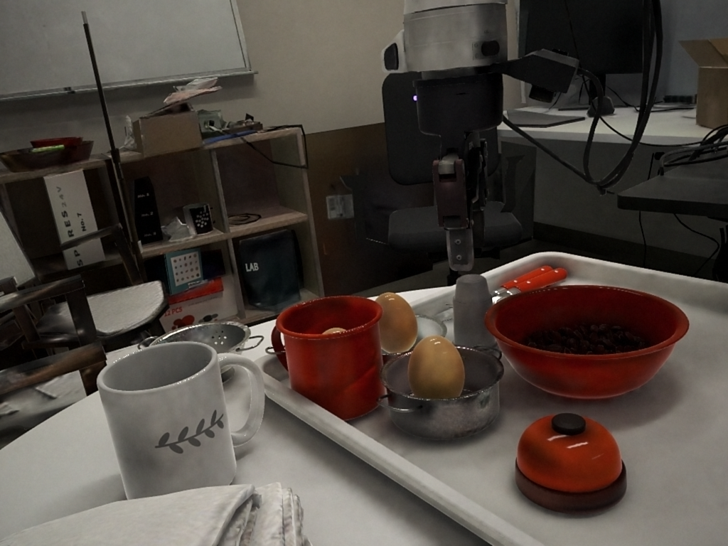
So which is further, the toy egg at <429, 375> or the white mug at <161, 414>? toy egg
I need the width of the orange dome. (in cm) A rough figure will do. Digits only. 7
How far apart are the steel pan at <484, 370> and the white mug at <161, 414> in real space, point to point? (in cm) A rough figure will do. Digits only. 26
